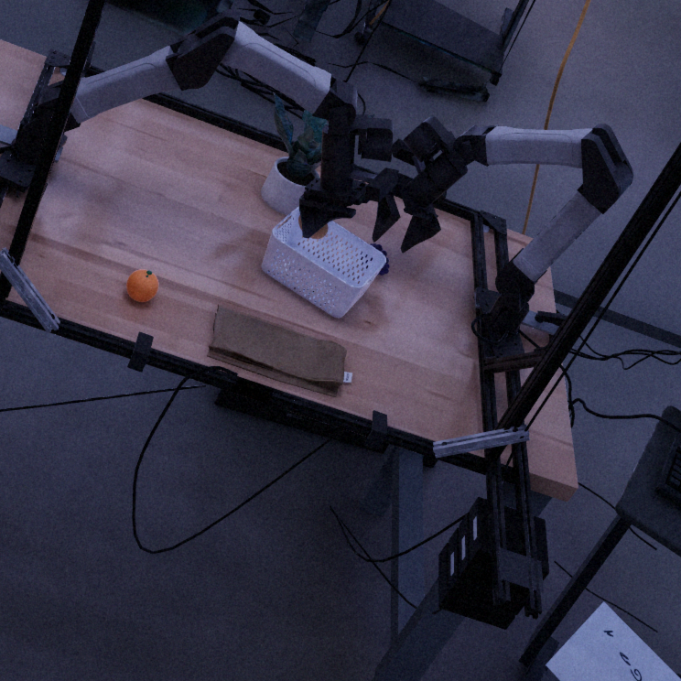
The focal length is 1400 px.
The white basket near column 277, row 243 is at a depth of 2.5 m.
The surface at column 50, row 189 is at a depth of 2.5 m.
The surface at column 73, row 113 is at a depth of 2.4 m.
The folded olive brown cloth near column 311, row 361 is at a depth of 2.4 m.
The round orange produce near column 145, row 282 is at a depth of 2.3 m.
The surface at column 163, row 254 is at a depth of 2.4 m.
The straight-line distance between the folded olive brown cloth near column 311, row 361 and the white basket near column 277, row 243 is 0.2 m.
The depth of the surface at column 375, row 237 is 2.6 m.
